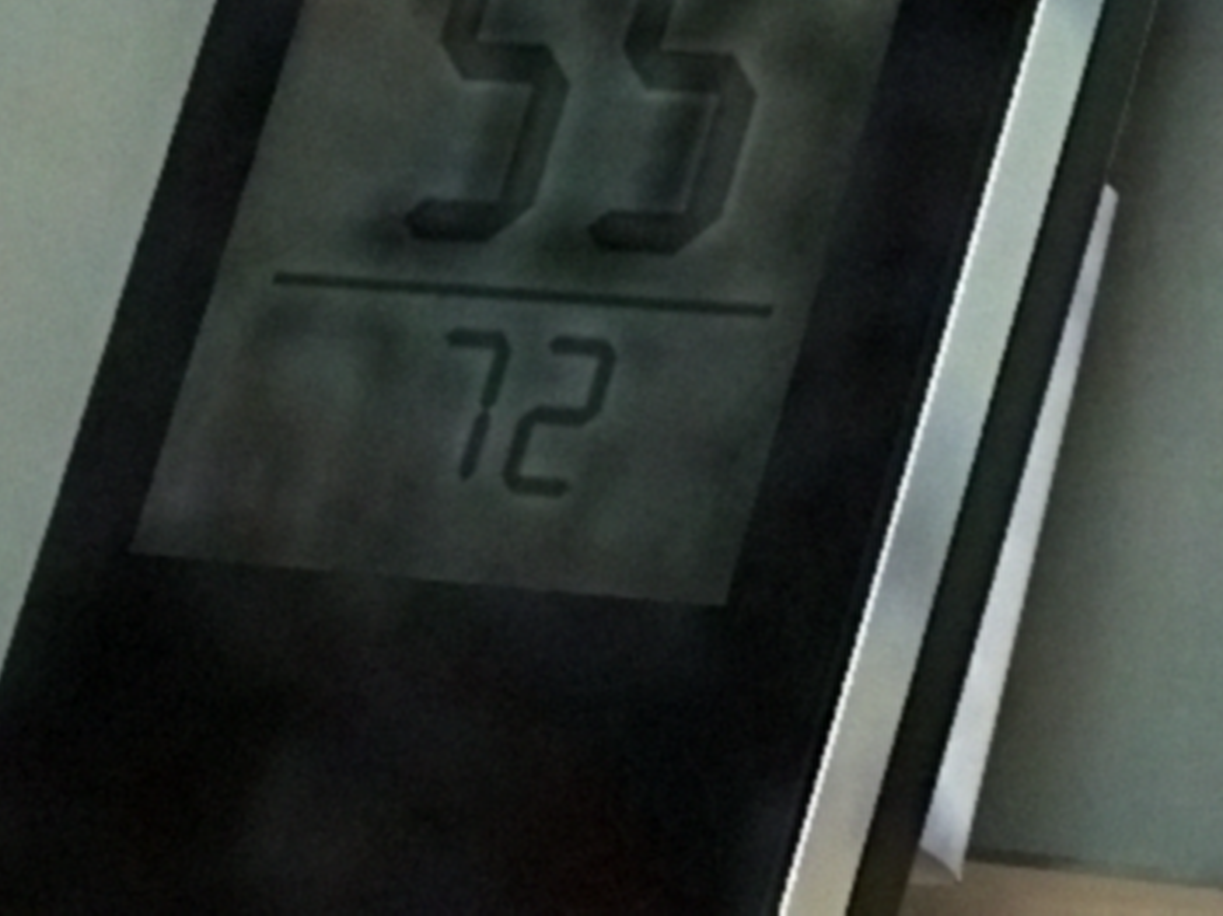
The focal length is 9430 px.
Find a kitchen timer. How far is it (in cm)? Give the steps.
Position in the image: (386, 452)
Opposite edges: (157, 176), (1072, 389)
Size in pixels = √((1072 − 157)² + (389 − 176)²) = 939 px
Physical size ≈ 5.8 cm
Depth = focal length × physical size ÷ size in pixels = 9430 × 5.8 ÷ 939 = 58.2 cm
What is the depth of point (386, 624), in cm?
55.3
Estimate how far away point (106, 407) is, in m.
0.572
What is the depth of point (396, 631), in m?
0.552
